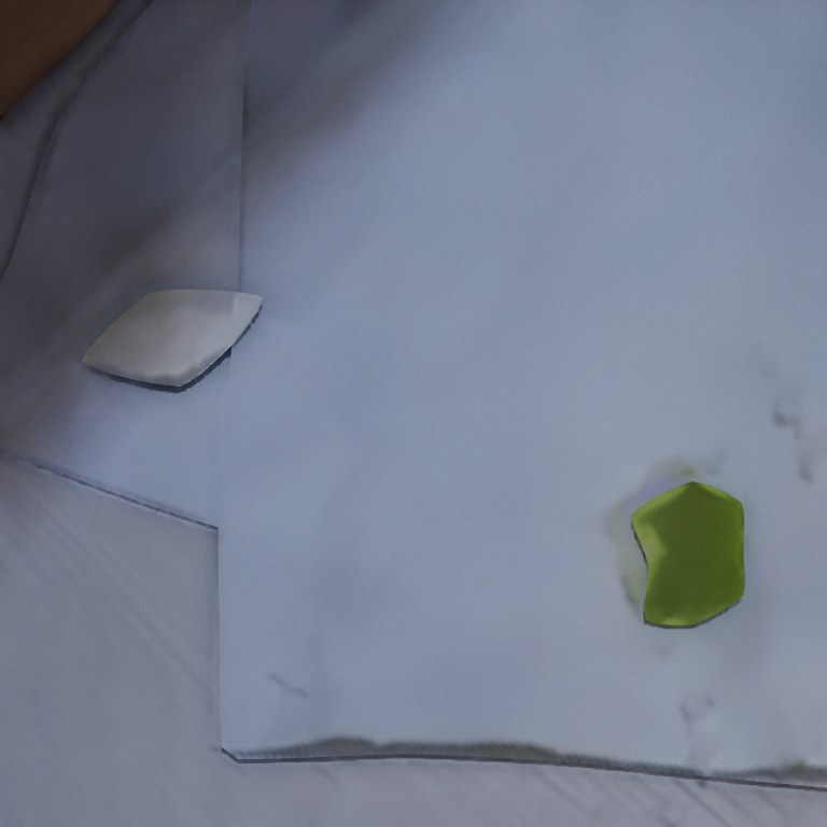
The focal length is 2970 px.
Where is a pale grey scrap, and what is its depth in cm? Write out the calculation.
Position in the image: (179, 328)
Edges: (143, 297), (207, 368)
Size in the image = √((207 - 143)² + (368 - 297)²) = 96 px
Physical size ≈ 2.0 cm
Distance = focal length · physical size / size in the image = 2970 · 2.0 / 96 = 61.9 cm
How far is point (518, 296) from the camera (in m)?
0.597
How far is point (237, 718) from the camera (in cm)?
55.5
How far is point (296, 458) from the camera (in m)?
0.577
